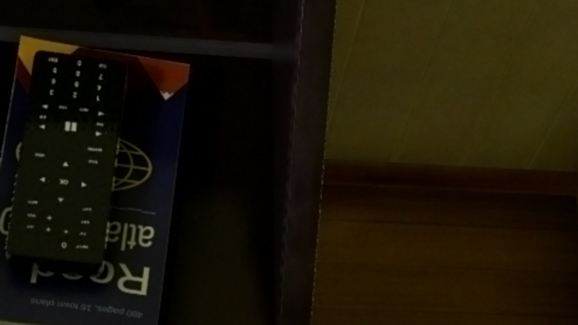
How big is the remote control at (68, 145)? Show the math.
True span ~ 14.0 cm
Endpoints: (52, 272), (80, 55)
Span in pixels = sqrt((80 - 52)**2 + (272 - 55)**2) = 219 px
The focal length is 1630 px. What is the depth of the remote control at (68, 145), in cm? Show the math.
Distance from the camera = focal length * true span / span in pixels = 1630 * 14.0 / 219 = 104.2 cm
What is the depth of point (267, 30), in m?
1.092
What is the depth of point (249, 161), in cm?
106.5
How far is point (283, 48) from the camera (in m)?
1.010
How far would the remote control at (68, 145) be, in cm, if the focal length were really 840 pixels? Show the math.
Distance from the camera = focal length * true span / span in pixels = 840 * 14.0 / 219 = 53.7 cm
